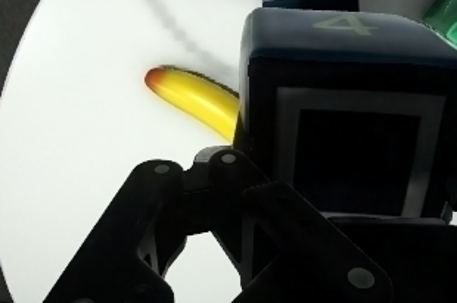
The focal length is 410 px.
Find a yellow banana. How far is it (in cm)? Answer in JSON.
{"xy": [223, 115], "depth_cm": 33.3}
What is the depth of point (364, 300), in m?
0.07
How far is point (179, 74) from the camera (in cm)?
33.5
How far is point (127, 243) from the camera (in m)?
0.09
